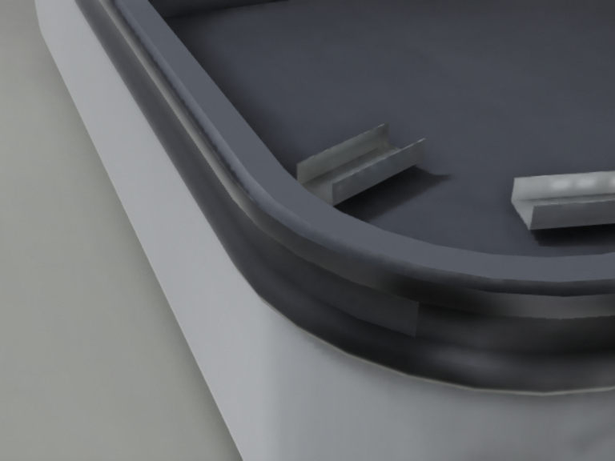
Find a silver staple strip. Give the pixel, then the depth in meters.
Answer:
(349, 173), 0.211 meters

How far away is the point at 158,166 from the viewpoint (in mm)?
144

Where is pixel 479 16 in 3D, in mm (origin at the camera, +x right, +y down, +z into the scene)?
(62, -77, 314)

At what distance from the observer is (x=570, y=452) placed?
0.093 meters

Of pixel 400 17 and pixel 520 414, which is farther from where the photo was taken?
pixel 400 17

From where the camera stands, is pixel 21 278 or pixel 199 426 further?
pixel 21 278

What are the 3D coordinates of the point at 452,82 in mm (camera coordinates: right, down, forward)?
(44, -45, 266)

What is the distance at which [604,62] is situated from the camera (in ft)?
0.920

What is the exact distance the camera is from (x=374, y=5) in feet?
1.059

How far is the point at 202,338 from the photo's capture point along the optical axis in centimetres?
14.2

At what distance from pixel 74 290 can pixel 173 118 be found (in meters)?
0.078

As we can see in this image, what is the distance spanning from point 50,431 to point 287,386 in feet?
0.220

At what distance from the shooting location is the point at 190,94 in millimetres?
112

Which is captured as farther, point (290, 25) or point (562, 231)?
point (290, 25)

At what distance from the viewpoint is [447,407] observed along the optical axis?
9.0 centimetres

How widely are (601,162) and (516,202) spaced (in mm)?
39

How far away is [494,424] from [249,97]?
0.180 metres

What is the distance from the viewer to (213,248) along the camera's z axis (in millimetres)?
120
